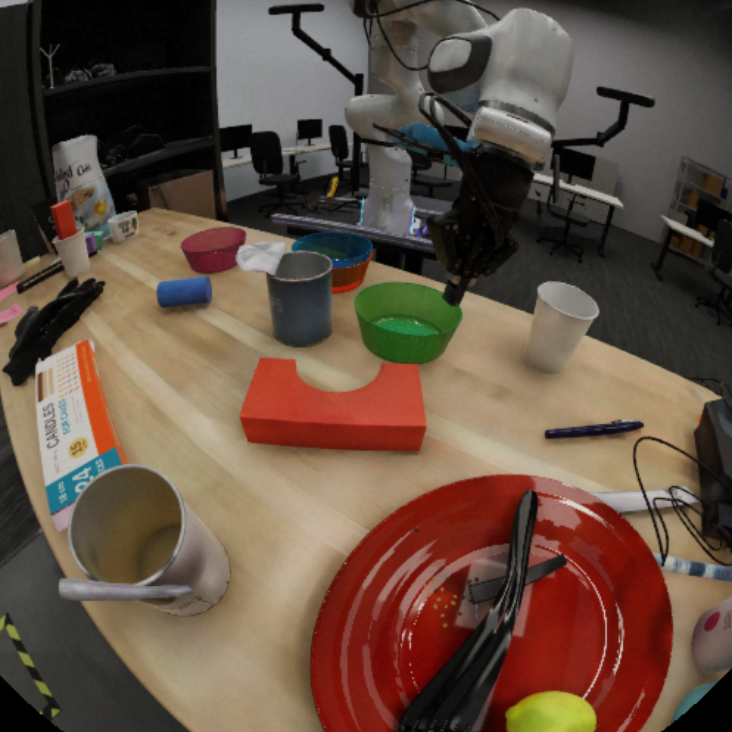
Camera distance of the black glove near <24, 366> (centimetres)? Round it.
31 centimetres
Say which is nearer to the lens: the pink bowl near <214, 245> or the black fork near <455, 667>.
the black fork
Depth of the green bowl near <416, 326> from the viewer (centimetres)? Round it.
42 centimetres
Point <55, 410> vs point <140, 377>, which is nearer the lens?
point <55, 410>
